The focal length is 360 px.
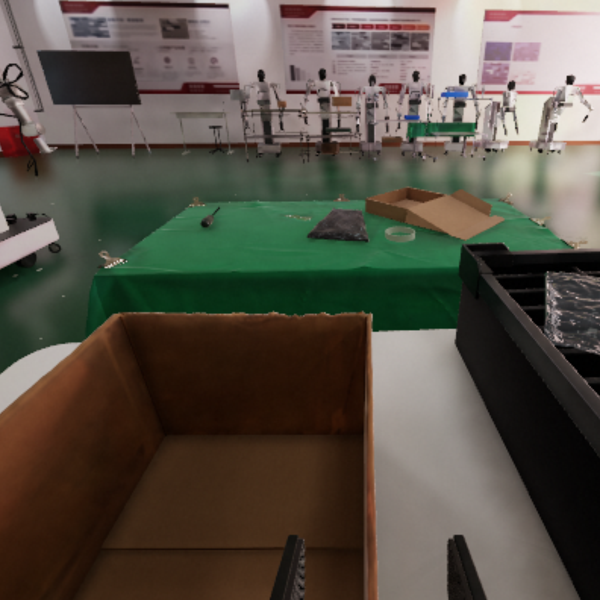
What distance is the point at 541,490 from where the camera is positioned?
308mm

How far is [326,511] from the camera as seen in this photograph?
1.144 feet

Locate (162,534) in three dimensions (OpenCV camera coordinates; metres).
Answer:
(-0.106, 0.193, 0.360)

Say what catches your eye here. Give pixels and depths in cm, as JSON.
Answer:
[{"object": "wrapped pack", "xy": [349, 229], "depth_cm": 104.3}, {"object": "open shallow carton", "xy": [465, 214], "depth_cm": 107.4}]

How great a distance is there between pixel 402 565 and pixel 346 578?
0.046 metres

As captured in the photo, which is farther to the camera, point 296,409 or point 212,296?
point 212,296

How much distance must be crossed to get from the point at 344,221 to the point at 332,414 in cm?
80.6

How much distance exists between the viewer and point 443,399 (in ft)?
1.451

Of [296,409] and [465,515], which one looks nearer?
[465,515]

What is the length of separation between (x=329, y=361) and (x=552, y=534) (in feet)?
0.783

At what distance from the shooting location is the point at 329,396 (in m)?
0.386

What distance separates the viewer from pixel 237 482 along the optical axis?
0.388m

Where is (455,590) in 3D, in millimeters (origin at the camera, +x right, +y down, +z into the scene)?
(46, 82, 107)

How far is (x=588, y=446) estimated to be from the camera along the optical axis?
0.776ft

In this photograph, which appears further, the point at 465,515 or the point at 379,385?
the point at 379,385

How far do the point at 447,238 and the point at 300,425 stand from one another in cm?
75.9

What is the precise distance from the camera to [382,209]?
3.768ft

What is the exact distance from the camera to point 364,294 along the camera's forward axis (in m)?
0.865
